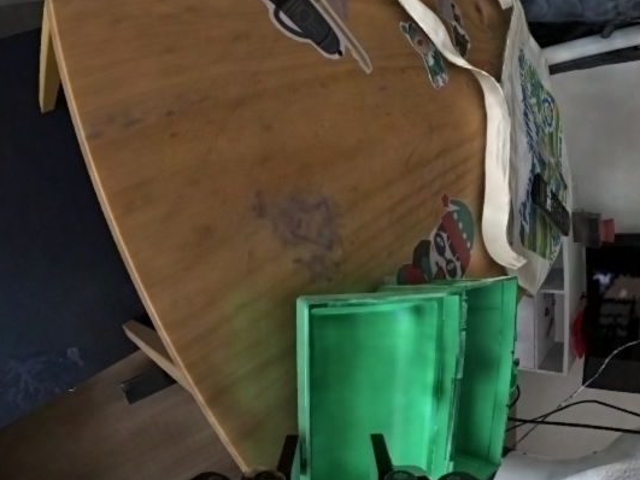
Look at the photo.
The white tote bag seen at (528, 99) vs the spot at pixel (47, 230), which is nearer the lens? white tote bag seen at (528, 99)
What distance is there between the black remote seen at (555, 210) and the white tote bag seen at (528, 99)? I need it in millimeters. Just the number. 142
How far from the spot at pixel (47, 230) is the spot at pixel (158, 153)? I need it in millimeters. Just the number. 530
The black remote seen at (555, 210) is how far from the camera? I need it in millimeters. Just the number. 410
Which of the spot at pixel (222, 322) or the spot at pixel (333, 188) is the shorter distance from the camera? spot at pixel (222, 322)
